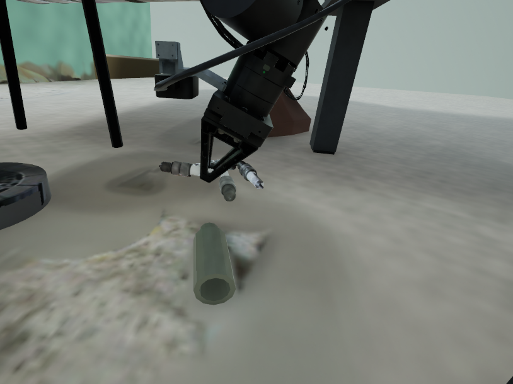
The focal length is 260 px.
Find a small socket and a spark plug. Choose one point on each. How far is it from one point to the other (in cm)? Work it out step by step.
Small socket: at (210, 264), depth ≈ 15.9 cm
Spark plug: at (185, 169), depth ≈ 31.9 cm
Offset in the image plane ≈ 7.8 cm
Depth offset = 31.9 − 15.9 = 16.0 cm
Total distance = √(offset in the image plane² + depth offset²) = √(7.8² + 16.0²) = 17.8 cm
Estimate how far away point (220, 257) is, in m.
0.167
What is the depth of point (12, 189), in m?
0.233
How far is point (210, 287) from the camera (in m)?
0.170
